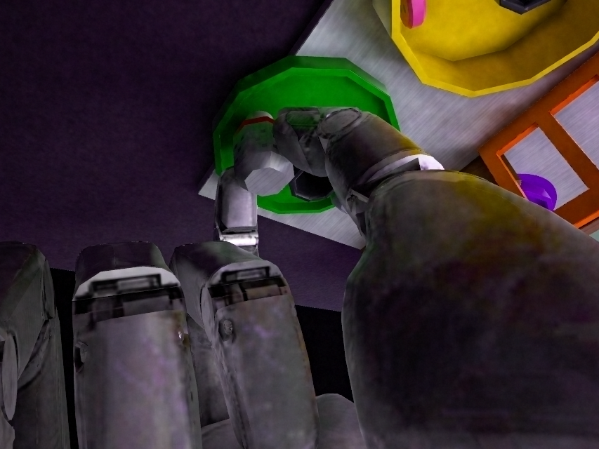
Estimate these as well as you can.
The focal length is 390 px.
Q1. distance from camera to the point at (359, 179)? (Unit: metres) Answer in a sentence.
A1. The distance from the camera to the point at (359, 179) is 0.086 m.

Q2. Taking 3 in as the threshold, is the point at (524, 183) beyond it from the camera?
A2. yes

